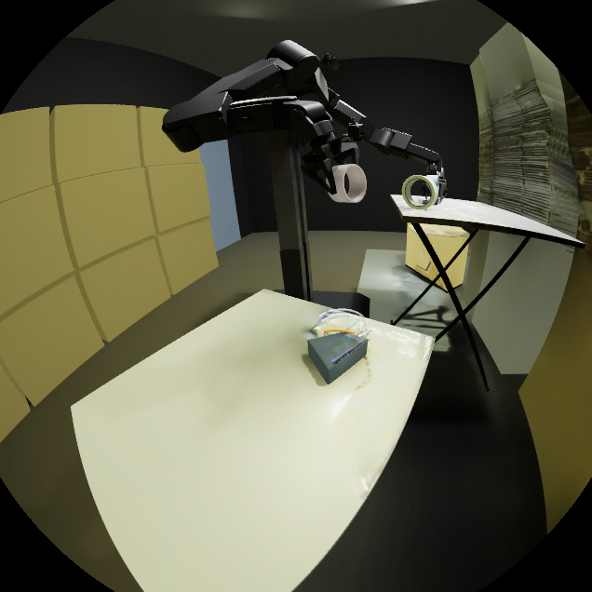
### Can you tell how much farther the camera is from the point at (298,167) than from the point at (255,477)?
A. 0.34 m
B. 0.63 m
B.

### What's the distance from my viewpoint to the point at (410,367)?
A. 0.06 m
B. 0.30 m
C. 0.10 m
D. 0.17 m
B.

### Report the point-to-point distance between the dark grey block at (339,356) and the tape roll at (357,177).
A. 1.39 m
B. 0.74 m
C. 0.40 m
C.

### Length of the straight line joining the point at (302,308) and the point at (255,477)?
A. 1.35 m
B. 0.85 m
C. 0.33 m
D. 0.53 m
C.

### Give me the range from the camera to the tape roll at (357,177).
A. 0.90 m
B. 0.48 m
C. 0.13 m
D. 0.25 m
B.

